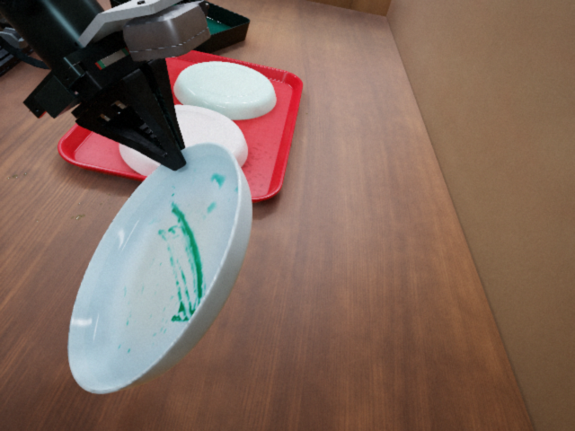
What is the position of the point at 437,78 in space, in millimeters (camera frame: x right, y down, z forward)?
(285, -261, 786)

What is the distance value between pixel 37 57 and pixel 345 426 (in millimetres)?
773

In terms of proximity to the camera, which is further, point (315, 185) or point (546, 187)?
point (315, 185)

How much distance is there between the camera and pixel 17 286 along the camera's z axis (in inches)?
15.95

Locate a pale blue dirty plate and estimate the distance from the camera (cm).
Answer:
(202, 225), 29.4 cm

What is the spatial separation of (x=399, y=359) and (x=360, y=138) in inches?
16.32

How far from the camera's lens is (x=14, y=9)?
10.44 inches

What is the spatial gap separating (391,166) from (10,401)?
57.1 cm

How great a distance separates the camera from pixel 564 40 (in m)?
0.451

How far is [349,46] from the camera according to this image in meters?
1.045

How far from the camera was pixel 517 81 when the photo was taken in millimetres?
523

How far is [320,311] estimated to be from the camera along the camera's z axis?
446 mm

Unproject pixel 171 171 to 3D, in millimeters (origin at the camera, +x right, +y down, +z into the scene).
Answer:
(-98, -37, 350)

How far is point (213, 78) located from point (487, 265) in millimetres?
535

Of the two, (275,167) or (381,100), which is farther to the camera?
(381,100)

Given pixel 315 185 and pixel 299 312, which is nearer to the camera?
pixel 299 312

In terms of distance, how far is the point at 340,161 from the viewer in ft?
2.174

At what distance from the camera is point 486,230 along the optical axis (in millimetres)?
529
